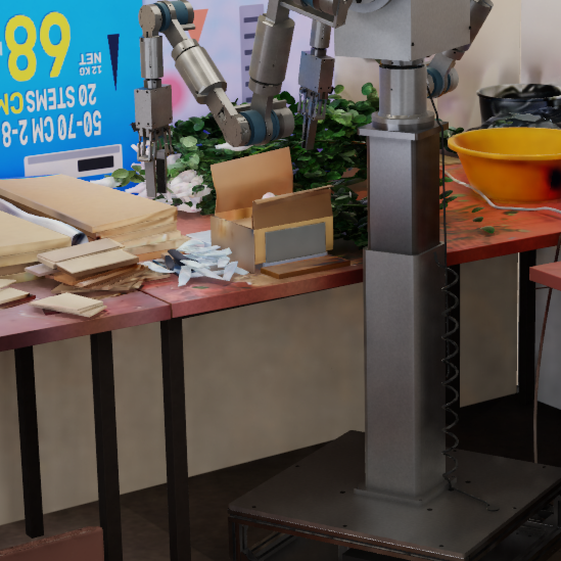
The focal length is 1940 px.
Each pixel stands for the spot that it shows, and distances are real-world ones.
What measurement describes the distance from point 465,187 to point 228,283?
1.078 meters

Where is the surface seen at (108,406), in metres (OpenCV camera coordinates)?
(-0.371, 0.272, 4.192)

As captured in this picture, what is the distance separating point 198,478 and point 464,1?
178.8cm

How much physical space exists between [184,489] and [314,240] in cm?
62.3

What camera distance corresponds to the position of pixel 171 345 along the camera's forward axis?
4.177 meters

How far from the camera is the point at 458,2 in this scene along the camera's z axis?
4076 millimetres

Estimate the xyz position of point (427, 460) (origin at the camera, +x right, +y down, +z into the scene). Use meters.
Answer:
(0.324, 0.396, 4.261)

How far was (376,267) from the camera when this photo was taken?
4162 mm

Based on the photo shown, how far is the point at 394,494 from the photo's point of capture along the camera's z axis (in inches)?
168.15

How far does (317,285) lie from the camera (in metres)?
4.226

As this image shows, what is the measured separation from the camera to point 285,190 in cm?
444.7

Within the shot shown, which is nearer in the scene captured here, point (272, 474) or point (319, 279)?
point (319, 279)

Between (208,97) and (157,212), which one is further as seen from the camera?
(157,212)

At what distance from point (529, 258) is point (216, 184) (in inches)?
65.43

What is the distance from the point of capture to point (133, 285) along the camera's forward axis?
4151 mm

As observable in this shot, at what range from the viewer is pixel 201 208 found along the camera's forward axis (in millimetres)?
4823

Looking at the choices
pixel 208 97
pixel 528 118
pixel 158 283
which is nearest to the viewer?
pixel 208 97

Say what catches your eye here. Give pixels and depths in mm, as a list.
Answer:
- small card (56,301): 3996 mm
- brown cardboard packaging (275,178): 4419 mm
- orange-yellow container (523,170): 4816 mm
